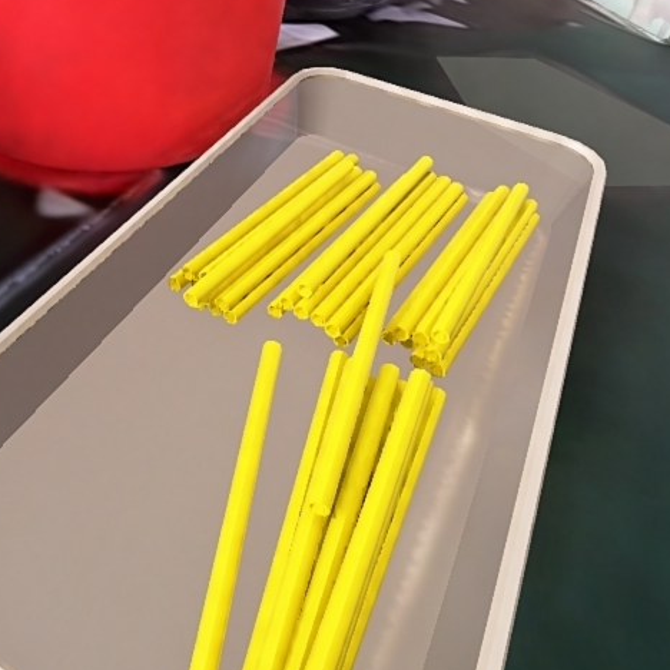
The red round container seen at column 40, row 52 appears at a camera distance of 12.5 centimeters.
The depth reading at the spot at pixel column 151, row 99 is 14.0 centimeters.
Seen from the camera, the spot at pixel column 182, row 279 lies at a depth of 12.6 centimeters.
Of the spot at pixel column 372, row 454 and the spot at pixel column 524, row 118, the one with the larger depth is the spot at pixel column 524, row 118.
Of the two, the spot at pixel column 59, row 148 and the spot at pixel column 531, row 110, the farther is the spot at pixel column 531, row 110.
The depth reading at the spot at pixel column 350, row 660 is 8.8 centimeters.
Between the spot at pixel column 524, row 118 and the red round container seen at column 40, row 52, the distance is 14.8 centimeters.
